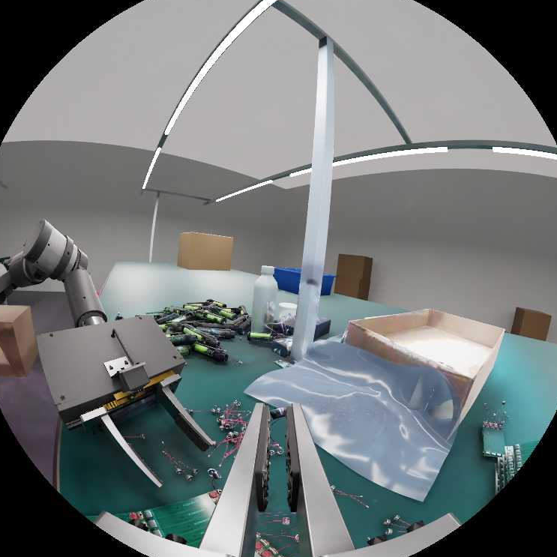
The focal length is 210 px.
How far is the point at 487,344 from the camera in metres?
0.368

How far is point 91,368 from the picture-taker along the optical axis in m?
0.128

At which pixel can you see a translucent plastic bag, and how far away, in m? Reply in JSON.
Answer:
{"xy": [349, 404], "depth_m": 0.259}

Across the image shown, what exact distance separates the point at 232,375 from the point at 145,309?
0.477 meters

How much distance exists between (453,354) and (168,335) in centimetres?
65.9

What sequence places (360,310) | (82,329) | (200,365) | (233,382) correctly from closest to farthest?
(82,329) < (233,382) < (200,365) < (360,310)

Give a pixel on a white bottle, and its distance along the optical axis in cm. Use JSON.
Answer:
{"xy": [268, 290], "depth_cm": 55.1}

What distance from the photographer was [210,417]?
24.1cm

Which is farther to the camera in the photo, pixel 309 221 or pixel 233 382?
pixel 309 221

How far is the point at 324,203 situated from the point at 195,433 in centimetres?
42.6

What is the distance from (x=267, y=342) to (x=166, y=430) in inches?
13.49

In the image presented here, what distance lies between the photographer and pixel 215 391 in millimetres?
304

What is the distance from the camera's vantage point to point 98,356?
0.144 m

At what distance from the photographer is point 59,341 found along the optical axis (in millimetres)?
119

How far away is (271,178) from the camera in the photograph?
1.778 meters

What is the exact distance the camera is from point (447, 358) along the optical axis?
0.328 meters

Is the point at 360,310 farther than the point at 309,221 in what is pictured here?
Yes

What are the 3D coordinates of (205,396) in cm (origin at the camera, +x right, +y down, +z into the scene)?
(-11.4, 18.6, 28.5)

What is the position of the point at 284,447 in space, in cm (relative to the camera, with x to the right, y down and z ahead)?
(0.7, 20.8, 20.4)
